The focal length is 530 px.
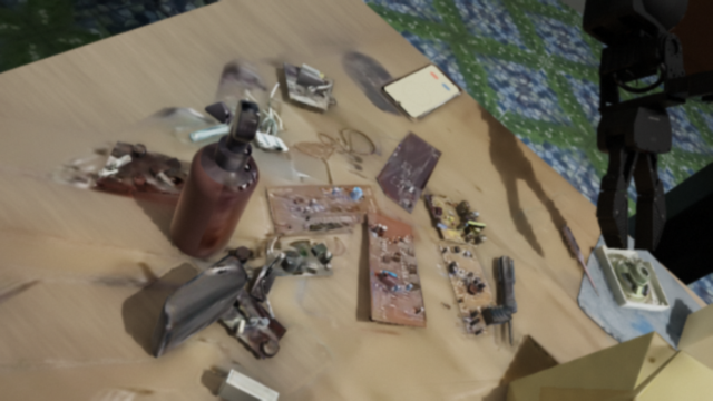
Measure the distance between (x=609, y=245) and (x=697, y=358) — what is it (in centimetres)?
25.0

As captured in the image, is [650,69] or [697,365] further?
[650,69]

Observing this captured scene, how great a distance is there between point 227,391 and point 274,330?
8.4 cm

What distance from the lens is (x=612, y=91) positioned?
76.4 centimetres

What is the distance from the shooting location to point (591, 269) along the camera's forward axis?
2.657 feet

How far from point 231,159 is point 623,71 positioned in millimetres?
567

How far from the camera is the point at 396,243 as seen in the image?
2.169ft

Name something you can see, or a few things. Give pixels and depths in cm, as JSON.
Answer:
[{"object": "small screwdriver", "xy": [569, 238], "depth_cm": 82.2}, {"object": "brown circuit board", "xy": [342, 208], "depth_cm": 66.6}, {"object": "reddish-brown bottle", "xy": [210, 201], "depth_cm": 46.9}, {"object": "dark purple-brown panel", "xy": [402, 163], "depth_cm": 76.4}]

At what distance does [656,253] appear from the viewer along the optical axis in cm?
119.2

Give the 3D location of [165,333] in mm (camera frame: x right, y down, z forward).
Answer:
(-154, 108, 430)

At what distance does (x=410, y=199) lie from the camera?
0.728 m

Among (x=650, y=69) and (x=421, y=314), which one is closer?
(x=421, y=314)

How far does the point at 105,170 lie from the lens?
535 millimetres

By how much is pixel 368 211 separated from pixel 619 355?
322 millimetres

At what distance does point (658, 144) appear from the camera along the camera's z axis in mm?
694

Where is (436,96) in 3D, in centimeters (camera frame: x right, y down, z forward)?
(13.3, -17.4, 88.9)

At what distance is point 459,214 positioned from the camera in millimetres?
747
